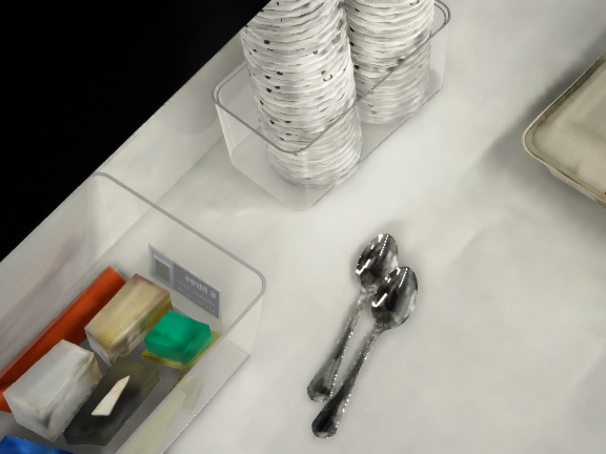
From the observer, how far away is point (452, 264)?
1353mm

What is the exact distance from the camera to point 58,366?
125.7cm

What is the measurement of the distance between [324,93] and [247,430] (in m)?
0.287

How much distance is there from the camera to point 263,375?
4.280 ft

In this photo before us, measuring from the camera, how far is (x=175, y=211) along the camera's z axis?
1.404 meters

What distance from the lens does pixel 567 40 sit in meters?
1.484

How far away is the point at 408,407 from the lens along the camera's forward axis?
50.35 inches

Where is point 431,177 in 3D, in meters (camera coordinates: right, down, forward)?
(0.117, -0.046, 1.406)

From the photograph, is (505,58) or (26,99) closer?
(26,99)

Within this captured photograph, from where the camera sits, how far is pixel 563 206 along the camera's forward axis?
1.379 meters

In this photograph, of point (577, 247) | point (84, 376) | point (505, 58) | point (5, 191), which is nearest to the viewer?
point (5, 191)

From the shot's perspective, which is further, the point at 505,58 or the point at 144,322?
the point at 505,58

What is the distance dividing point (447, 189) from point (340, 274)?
13.1 centimetres

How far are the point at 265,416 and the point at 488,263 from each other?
0.241m

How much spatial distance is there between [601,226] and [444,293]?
15.6 centimetres

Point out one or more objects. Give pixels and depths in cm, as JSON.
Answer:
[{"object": "metal spoon", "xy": [383, 252], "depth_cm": 135.1}, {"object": "green block", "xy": [170, 333], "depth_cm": 128.9}, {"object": "dark rectangular block", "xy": [140, 387], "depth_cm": 128.0}]

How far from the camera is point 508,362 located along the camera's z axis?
1296mm

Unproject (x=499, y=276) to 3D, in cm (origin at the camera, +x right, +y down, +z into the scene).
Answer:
(17.1, 4.4, 134.3)
